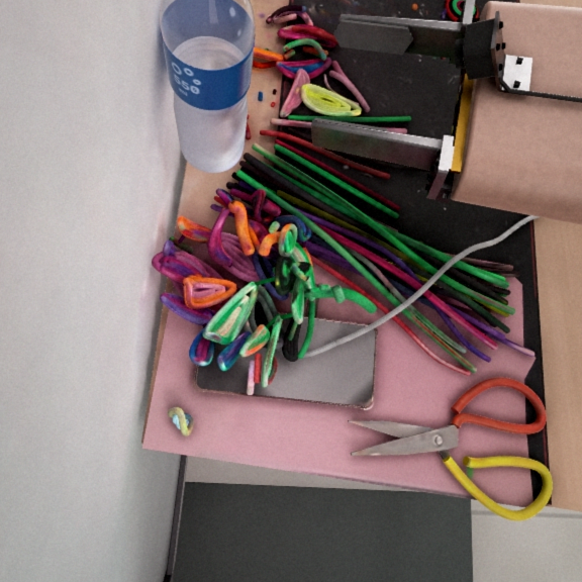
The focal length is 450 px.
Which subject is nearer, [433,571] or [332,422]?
[332,422]

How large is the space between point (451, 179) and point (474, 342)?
0.214m

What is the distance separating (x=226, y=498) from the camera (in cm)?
106.8

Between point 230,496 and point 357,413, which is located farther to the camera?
point 230,496

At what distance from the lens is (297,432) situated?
405 millimetres

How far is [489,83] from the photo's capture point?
278mm

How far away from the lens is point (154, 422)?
389 mm

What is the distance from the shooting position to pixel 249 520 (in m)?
1.066

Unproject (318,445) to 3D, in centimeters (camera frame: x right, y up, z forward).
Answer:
(2.5, -13.7, 40.6)

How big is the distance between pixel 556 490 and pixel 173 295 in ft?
1.315

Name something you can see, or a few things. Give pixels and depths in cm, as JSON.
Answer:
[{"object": "white cord", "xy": [493, 243], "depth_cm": 43.2}, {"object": "long green stick", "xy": [342, 250], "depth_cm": 41.0}, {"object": "water bottle", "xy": [215, 69], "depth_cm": 29.1}, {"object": "purple pipe cleaner flower", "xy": [184, 264], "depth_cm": 38.0}, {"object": "scissors", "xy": [445, 442], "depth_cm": 41.6}, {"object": "pipe cleaner flowers", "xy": [224, 324], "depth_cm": 36.6}]

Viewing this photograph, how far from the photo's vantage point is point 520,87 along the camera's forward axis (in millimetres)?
271

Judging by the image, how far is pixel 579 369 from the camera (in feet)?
1.522

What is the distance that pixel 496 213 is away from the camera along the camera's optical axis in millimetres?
482

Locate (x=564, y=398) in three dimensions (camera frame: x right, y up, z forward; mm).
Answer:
(275, -108, 455)

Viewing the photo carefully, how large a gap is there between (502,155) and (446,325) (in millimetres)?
217

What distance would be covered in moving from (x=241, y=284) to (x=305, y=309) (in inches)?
2.56
